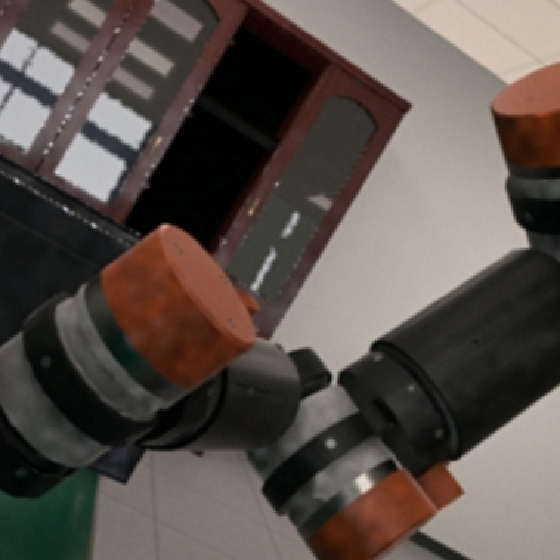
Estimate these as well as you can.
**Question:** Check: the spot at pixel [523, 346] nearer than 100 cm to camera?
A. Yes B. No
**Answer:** A

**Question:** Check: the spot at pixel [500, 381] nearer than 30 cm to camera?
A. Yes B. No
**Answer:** B

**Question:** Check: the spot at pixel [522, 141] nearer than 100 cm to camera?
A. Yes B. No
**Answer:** A

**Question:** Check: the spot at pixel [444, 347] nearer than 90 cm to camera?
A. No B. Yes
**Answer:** B

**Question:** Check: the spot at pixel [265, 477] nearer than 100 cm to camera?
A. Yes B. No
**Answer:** A

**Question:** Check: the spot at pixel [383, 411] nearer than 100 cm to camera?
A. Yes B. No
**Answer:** A

